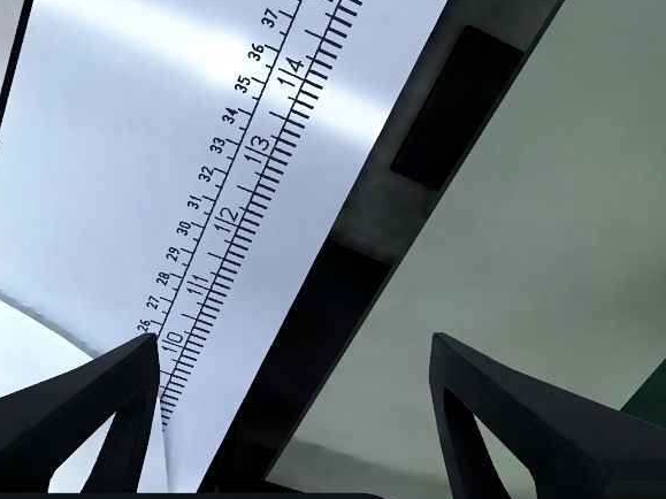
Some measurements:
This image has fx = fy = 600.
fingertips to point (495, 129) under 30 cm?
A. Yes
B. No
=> B
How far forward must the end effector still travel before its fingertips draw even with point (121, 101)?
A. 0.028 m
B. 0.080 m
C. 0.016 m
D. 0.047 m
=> D
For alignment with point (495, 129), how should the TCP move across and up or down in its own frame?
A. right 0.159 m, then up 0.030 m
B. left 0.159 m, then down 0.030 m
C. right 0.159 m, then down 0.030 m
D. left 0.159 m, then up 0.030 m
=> C
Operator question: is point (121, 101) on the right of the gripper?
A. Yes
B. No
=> B
